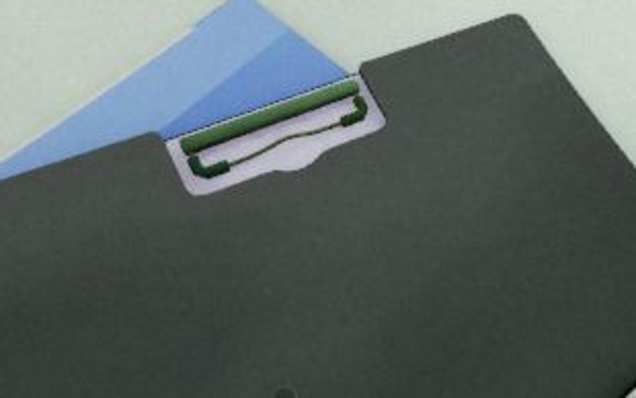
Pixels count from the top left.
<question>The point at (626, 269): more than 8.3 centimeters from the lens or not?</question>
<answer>yes</answer>
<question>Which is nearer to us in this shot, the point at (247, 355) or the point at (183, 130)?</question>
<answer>the point at (247, 355)</answer>
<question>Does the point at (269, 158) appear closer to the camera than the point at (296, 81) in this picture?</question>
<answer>yes</answer>
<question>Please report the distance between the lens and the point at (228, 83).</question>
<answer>approximately 22 centimeters</answer>
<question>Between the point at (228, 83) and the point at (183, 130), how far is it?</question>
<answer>approximately 4 centimeters</answer>
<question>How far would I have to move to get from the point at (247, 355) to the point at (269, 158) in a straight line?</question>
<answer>approximately 9 centimeters</answer>
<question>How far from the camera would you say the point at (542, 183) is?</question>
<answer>approximately 20 centimeters</answer>
